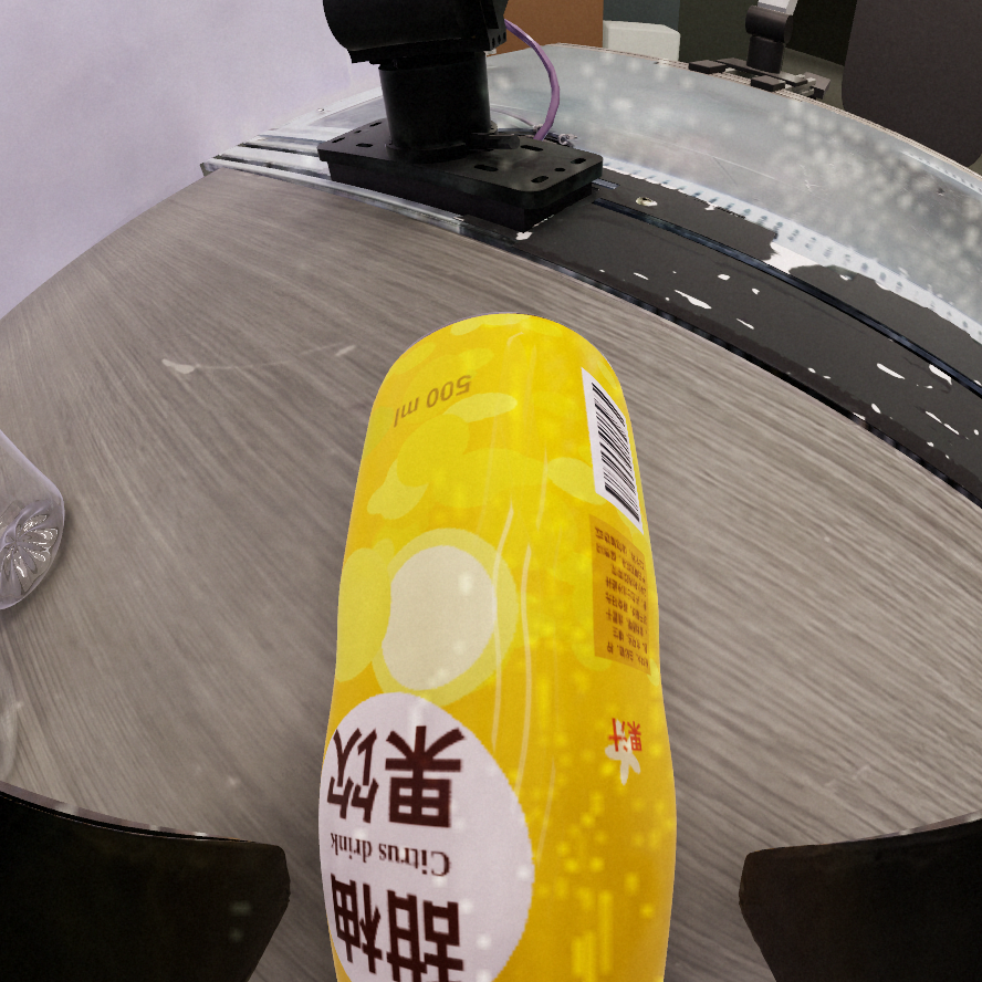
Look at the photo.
- The gripper must shift which way to line up with the spot at pixel (x=165, y=699), left or right?
- Left.
- Is the spot at pixel (x=295, y=340) less than 10 centimetres away from the gripper tips or not? Return a boolean.
- False
- Is the robot's tool lined up with the spot at pixel (x=526, y=539), allowing 4 centimetres of error? Return a boolean.
- False
- In the direction the gripper is pointing, how far off is the spot at pixel (x=526, y=539)?
- Approx. 1.1 centimetres.
